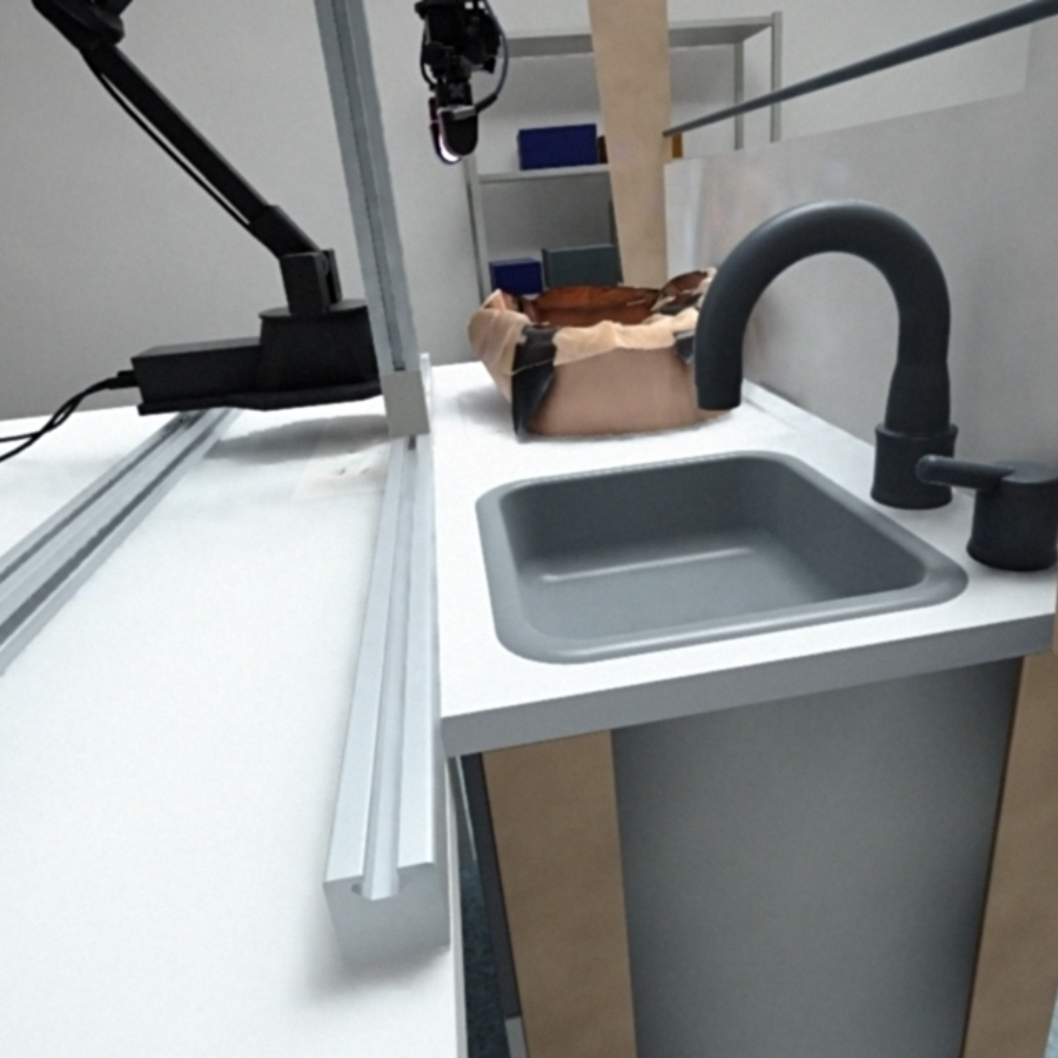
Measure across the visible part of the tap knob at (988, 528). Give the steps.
Real size: about 4.8 cm
Edge pixels: (986, 565), (992, 461)
Apparent size = sqrt((992 - 986)^2 + (565 - 461)^2) = 104 px
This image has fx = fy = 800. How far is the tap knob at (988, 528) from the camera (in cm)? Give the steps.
Distance from the camera = focal length * real size / apparent size = 800 * 4.8 / 104 = 36.9 cm
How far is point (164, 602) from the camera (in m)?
0.44
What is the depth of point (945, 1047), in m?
0.42
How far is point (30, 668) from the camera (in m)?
0.38
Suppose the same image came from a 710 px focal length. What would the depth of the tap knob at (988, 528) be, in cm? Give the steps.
Distance from the camera = focal length * real size / apparent size = 710 * 4.8 / 104 = 32.8 cm
